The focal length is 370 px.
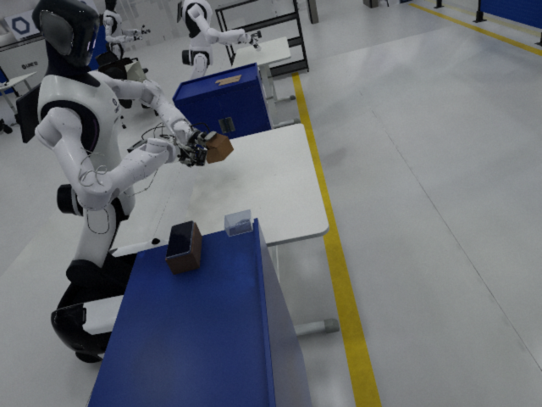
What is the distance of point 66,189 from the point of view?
171.3 centimetres

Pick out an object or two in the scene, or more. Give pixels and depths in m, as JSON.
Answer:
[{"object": "clear plastic box", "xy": [236, 230], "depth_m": 1.174}, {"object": "brown cardboard carton", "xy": [215, 146], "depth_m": 1.671}, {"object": "brown box", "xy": [186, 261], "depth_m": 1.079}]

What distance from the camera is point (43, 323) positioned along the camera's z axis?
236.0 centimetres

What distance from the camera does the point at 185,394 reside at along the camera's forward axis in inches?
30.68

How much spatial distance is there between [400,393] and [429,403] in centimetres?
10.8

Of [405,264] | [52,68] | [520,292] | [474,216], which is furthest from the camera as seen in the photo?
[474,216]

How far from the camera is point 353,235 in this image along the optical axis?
2.326 meters

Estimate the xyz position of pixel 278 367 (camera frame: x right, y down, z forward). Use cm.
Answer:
(1.6, 37.2, 84.5)

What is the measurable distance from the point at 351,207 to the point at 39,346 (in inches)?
83.77

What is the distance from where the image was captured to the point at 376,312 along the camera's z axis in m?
1.831

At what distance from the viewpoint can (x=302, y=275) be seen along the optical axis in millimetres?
2150

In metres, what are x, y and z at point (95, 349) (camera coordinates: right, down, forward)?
(-0.857, 0.713, 1.814)

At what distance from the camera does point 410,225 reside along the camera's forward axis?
7.468 ft

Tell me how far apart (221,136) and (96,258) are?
0.866 meters

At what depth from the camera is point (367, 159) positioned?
3.017 metres

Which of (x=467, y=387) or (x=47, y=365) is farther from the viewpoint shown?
(x=47, y=365)

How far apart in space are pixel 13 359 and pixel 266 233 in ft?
6.077

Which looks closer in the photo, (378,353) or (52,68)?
(52,68)
